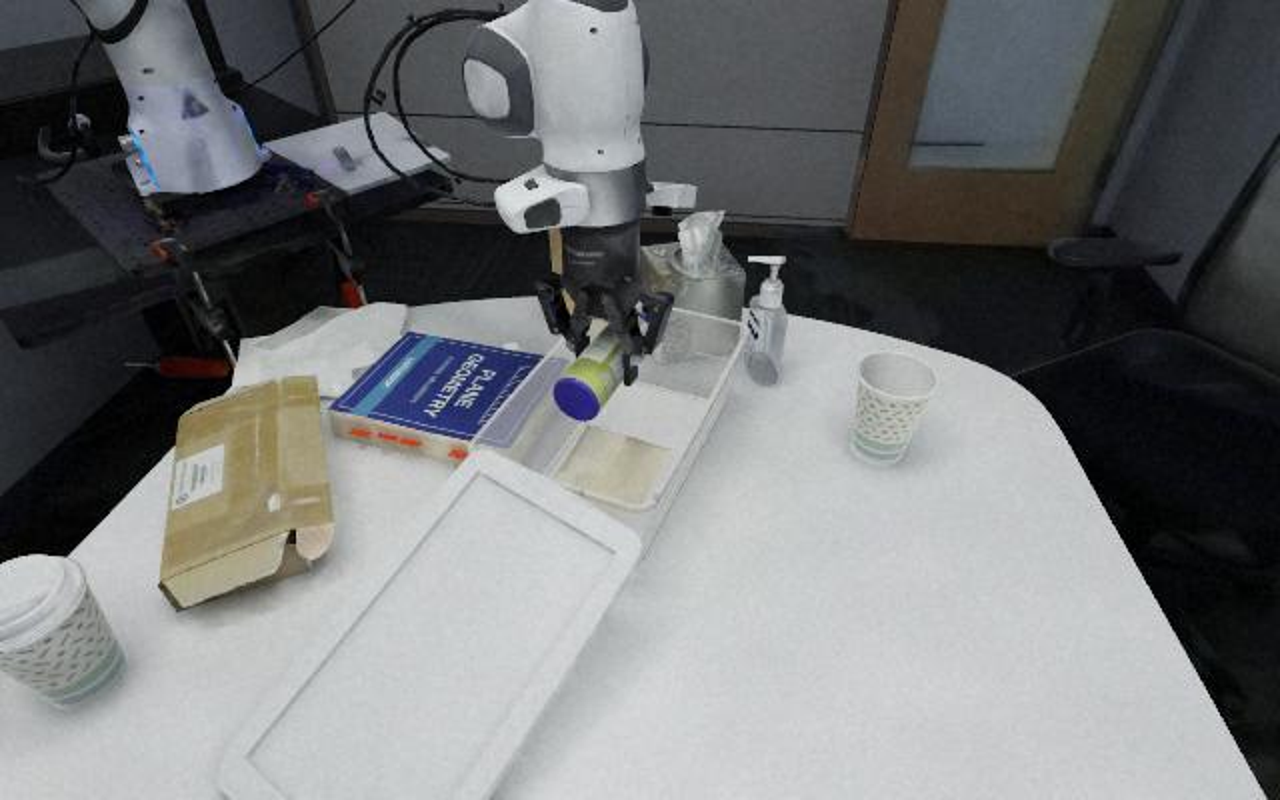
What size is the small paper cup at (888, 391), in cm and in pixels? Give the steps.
Physical span ≈ 13.1 cm
Opposite edges: (855, 453), (909, 354)
Apparent span = √((909 − 855)² + (453 − 354)²) = 113 px
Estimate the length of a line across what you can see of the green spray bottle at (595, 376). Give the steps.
Physical span ≈ 4.9 cm
Opposite edges: (576, 359), (613, 392)
Apparent span = √((613 − 576)² + (392 − 359)²) = 50 px
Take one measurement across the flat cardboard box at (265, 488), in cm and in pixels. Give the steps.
Physical span ≈ 16.6 cm
Opposite edges: (168, 501), (329, 481)
Apparent span = √((329 − 168)² + (501 − 481)²) = 162 px
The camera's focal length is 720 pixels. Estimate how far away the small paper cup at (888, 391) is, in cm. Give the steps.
Distance from the camera = focal length × physical span / apparent span = 720 × 13.1 / 113 = 83.5 cm
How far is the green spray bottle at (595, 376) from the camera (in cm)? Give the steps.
Distance from the camera = focal length × physical span / apparent span = 720 × 4.9 / 50 = 70.6 cm
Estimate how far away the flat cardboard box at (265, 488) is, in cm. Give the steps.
Distance from the camera = focal length × physical span / apparent span = 720 × 16.6 / 162 = 73.8 cm
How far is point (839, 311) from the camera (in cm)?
244.3
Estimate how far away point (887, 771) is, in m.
0.58
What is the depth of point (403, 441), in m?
0.84
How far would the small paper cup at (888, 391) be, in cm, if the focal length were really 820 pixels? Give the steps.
Distance from the camera = focal length × physical span / apparent span = 820 × 13.1 / 113 = 95.1 cm
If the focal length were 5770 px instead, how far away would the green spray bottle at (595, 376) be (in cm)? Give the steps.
Distance from the camera = focal length × physical span / apparent span = 5770 × 4.9 / 50 = 565.5 cm
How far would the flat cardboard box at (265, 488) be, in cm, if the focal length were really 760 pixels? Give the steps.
Distance from the camera = focal length × physical span / apparent span = 760 × 16.6 / 162 = 77.9 cm
